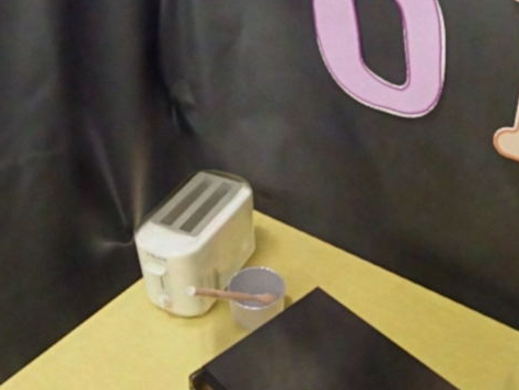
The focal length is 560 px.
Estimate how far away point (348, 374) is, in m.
0.65
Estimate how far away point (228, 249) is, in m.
1.01
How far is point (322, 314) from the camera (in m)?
0.73
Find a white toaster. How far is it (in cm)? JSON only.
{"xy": [191, 252], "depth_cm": 91.4}
